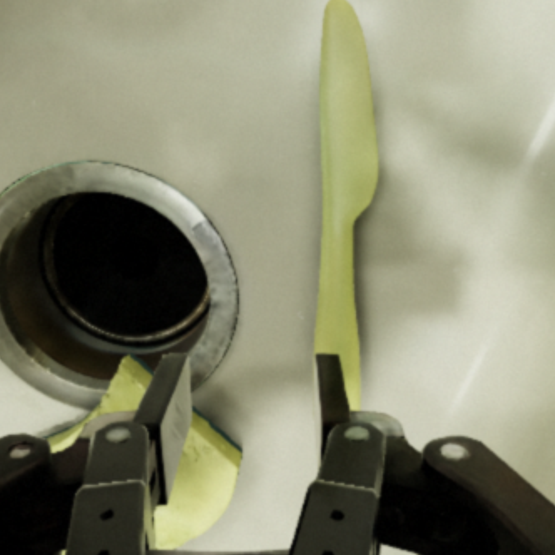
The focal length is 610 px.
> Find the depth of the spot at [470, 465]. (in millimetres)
118 millimetres
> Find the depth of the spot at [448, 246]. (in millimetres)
240 millimetres
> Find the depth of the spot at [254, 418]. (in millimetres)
275 millimetres
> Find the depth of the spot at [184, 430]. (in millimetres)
168 millimetres
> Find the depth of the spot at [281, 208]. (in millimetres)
242 millimetres
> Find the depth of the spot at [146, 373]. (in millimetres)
263 millimetres
